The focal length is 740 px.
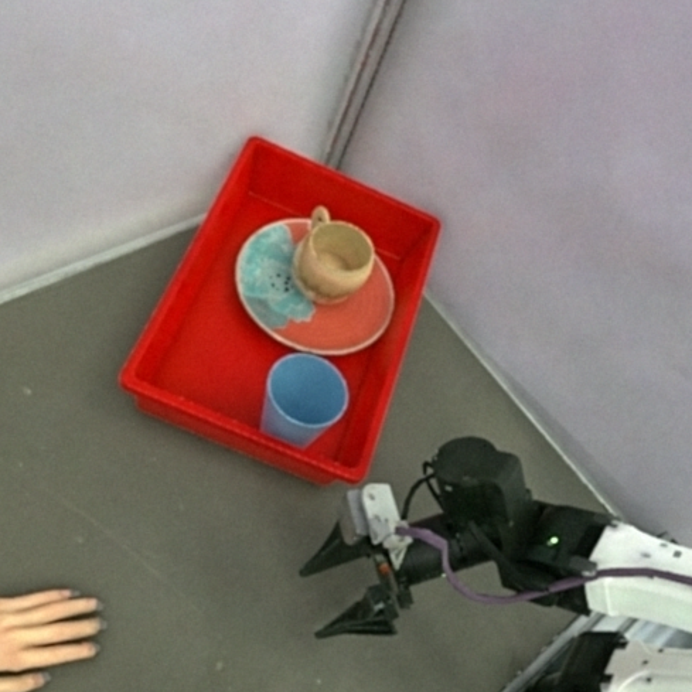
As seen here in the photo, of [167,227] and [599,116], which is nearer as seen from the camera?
[599,116]

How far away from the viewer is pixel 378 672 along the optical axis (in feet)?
2.584

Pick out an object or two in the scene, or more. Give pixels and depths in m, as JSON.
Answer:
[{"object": "blue cup", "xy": [302, 404], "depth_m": 0.882}]

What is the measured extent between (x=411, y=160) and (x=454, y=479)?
600mm

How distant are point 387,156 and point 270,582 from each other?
64.0cm

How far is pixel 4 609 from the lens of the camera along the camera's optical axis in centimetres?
67.8

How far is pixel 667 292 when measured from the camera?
34.33 inches

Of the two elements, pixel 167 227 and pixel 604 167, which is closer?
pixel 604 167

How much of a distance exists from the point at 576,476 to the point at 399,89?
0.577 m

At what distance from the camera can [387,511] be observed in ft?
2.025

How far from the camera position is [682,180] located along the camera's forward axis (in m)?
0.812

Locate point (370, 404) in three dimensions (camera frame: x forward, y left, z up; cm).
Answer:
(90.7, -2.9, -7.2)

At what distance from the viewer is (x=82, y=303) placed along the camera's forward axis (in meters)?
0.928

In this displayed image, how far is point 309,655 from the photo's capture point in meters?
0.775

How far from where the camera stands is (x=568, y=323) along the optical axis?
993 mm

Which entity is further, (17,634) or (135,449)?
(135,449)

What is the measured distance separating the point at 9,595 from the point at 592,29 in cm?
83.8

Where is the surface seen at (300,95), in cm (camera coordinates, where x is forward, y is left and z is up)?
(106.3, 6.4, 34.3)
